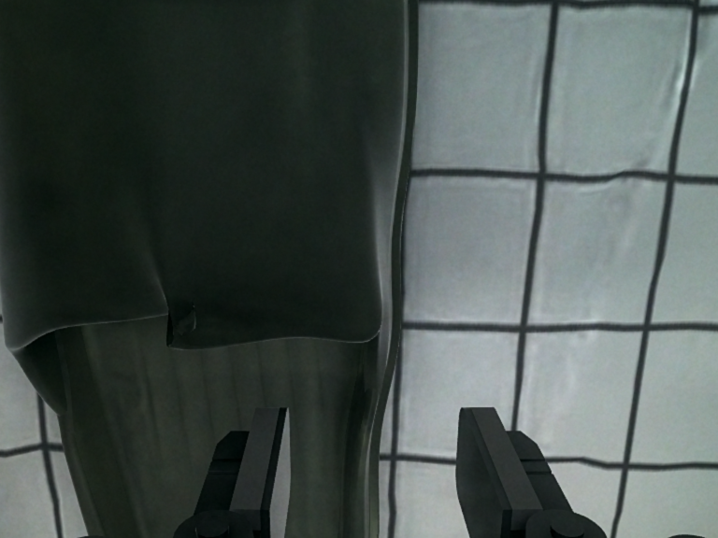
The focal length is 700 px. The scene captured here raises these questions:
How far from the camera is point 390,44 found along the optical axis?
6.60 inches

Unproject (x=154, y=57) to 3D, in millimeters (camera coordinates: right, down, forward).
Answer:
(-41, -43, 140)

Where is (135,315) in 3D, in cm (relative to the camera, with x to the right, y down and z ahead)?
(-4.5, 0.9, 13.9)

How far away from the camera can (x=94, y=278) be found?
14.2 cm

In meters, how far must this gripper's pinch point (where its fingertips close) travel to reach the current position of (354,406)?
0.057

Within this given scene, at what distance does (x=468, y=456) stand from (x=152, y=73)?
0.329 feet

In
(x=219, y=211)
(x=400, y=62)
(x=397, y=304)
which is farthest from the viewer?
(x=397, y=304)

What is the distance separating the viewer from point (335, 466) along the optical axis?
0.213 metres

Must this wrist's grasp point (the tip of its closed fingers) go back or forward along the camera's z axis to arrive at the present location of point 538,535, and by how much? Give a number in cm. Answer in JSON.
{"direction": "back", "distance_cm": 4.0}

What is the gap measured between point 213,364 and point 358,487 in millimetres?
55

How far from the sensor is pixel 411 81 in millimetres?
184

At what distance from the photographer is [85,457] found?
0.195 metres

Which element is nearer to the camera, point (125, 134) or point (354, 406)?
point (125, 134)

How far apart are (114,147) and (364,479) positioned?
0.117 meters

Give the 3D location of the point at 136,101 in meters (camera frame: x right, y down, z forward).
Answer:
(-0.045, -0.034, 0.139)

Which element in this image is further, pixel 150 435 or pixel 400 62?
pixel 150 435

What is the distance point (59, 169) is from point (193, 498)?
0.118 meters

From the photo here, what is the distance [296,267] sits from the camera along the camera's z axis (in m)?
0.146

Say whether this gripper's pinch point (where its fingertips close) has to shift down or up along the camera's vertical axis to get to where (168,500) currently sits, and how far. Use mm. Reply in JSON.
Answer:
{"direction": "down", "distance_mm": 32}

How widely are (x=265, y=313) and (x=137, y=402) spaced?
0.283 ft

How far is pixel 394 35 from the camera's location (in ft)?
0.553

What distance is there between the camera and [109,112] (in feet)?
0.460

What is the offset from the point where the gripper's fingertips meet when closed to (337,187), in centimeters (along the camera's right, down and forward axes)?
(-0.8, -5.8, 0.6)

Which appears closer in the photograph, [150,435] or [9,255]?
[9,255]

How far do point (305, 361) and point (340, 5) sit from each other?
0.101 metres

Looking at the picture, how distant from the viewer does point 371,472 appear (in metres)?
0.211

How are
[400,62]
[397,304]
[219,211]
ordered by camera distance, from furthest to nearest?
[397,304]
[400,62]
[219,211]
